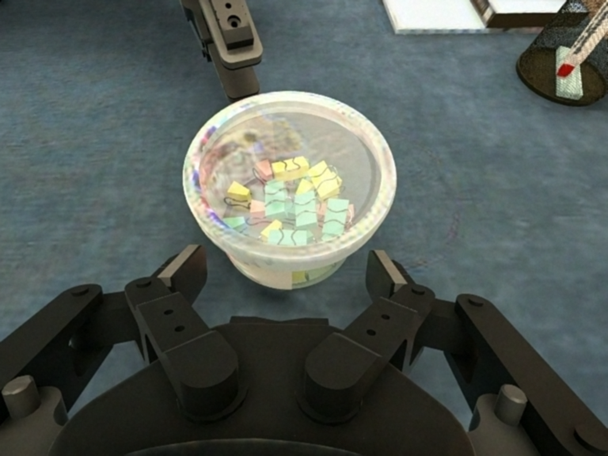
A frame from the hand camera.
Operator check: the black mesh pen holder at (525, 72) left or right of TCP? right
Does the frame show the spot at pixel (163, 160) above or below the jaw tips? above
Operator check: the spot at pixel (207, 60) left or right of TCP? left
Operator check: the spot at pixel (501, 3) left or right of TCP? right
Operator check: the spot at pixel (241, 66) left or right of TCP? left
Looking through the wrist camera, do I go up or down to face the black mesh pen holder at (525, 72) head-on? up
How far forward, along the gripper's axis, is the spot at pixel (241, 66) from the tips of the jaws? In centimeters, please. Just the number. 2.7
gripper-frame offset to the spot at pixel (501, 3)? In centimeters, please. 21.9 right, 19.5 up, 20.8 forward
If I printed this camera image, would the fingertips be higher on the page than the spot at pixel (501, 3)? no
